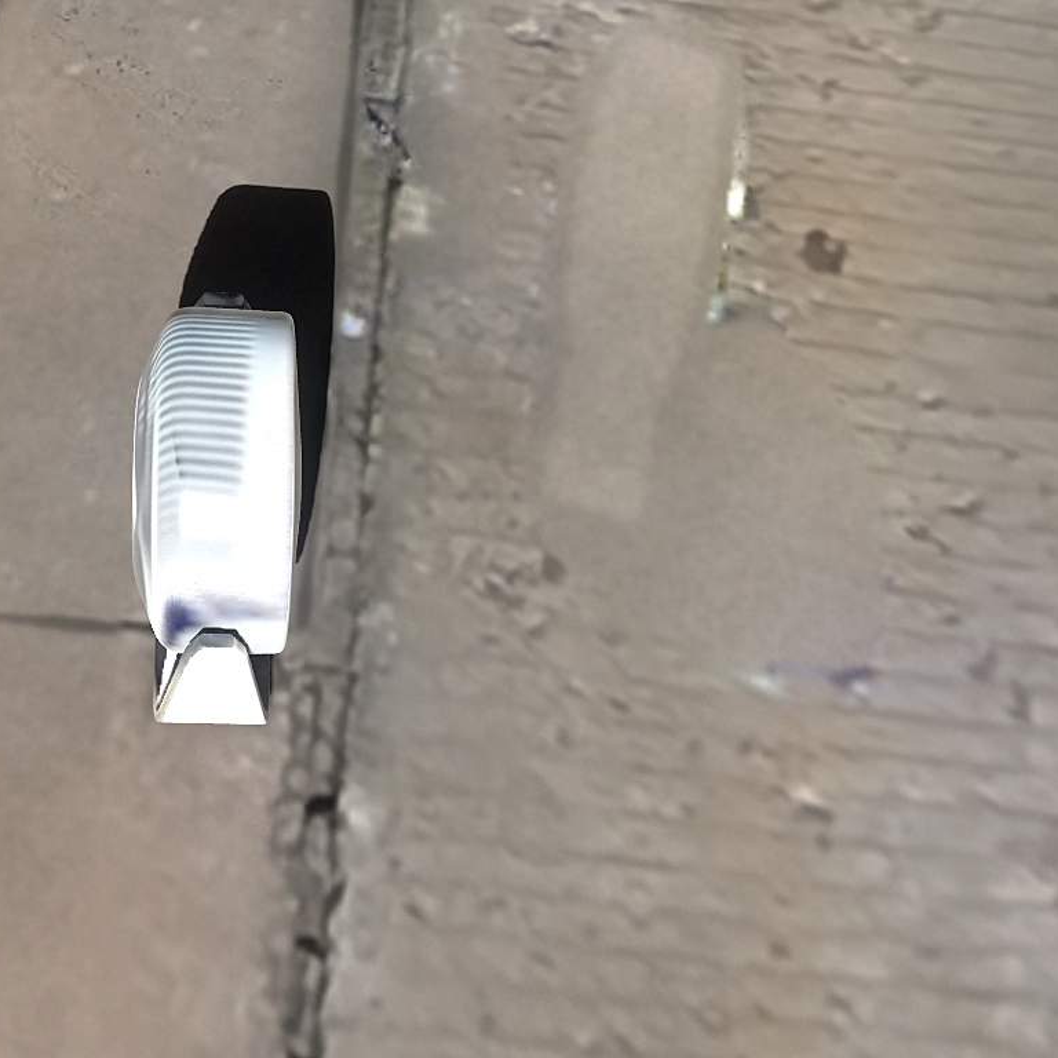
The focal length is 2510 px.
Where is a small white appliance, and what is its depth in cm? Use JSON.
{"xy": [239, 597], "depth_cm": 117.6}
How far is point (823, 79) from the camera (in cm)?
151.7
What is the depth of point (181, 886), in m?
1.289
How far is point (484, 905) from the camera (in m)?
1.302
